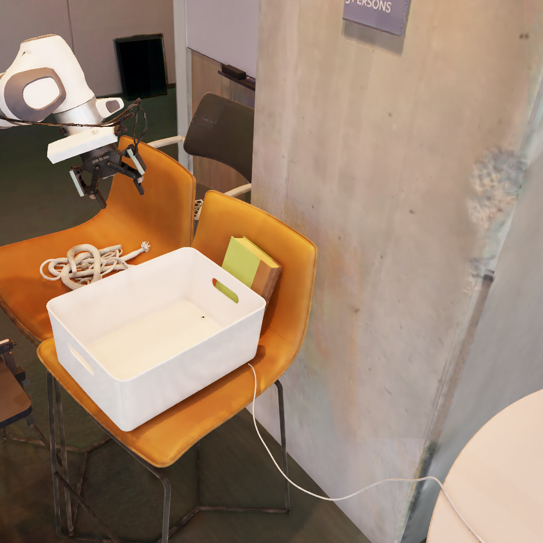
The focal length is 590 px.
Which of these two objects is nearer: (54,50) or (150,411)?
(54,50)

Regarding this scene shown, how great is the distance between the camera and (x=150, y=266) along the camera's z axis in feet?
4.50

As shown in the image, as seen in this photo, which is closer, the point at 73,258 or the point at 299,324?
the point at 299,324

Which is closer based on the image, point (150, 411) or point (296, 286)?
point (150, 411)

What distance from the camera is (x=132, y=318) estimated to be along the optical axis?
140.4 cm

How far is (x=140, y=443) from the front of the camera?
3.746 ft

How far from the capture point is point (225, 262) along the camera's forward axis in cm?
140.4

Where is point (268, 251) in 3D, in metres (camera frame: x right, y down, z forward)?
(-0.008, -0.046, 1.357)

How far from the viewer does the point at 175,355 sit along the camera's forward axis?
1.12 metres

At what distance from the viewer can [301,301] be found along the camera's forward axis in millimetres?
1317

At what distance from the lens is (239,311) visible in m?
1.36

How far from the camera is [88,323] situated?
1310mm

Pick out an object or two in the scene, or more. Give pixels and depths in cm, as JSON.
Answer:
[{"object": "thick white rope", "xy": [64, 275], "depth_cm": 154.9}, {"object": "white cable", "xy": [441, 485], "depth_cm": 71.3}, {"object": "white basket", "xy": [151, 360], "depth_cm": 131.8}]

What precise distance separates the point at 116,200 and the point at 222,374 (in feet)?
2.42

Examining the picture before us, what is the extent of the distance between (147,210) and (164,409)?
0.69 m

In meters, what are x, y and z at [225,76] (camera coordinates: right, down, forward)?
(-0.201, -0.854, 2.567)

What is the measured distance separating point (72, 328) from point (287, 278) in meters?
0.49

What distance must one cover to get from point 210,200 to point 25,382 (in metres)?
0.59
